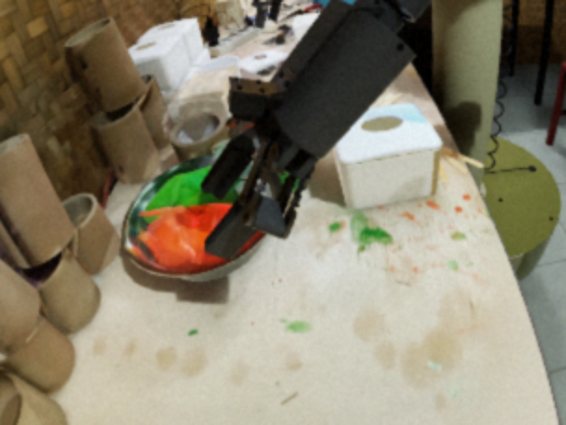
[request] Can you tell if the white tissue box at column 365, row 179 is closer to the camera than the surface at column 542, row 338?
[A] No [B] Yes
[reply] [B]
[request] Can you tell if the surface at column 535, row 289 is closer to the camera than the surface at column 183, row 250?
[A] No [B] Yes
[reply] [A]
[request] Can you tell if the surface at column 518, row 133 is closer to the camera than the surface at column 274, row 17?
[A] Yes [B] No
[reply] [B]
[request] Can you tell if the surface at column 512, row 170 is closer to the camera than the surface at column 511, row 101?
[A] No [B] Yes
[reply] [B]
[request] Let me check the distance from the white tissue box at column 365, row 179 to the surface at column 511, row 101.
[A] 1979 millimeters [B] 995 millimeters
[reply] [A]
